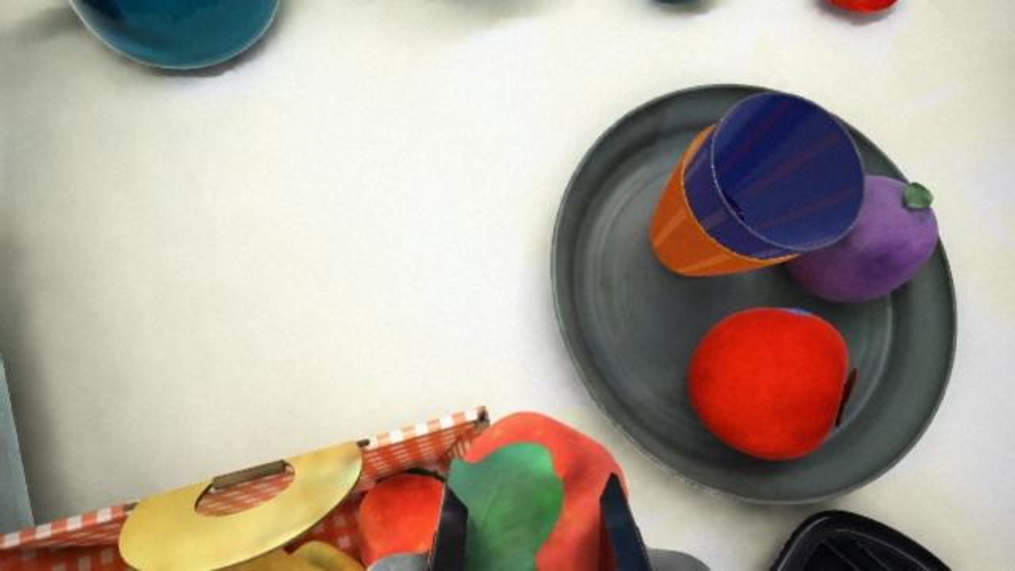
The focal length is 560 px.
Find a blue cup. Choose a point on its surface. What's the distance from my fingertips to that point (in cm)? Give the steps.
Where the fingertips would meet: at (532, 509), depth ≈ 14.1 cm
Blue cup: at (760, 199), depth ≈ 32.1 cm
Ahead = object depth − fingertip depth = 32.1 − 14.1 = 18.0 cm
Right of the fingertips ≈ 13.9 cm
Down from the fingertips ≈ -10.6 cm
Total distance = √(ahead² + right² + down²) = √(18.0² + 13.9² + (-10.6)²) = 25.1 cm
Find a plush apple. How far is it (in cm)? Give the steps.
Position in the image: (754, 373)
Edge pixels: (742, 451), (797, 309)
Apparent size = √((797 − 742)² + (451 − 309)²) = 152 px
Physical size ≈ 7.8 cm
Distance = focal length × physical size / apparent size = 560 × 7.8 / 152 = 28.7 cm
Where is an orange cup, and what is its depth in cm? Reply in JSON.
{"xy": [679, 222], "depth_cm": 28.7}
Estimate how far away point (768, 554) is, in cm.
32.6
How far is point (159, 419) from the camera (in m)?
0.298
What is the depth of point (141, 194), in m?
0.323
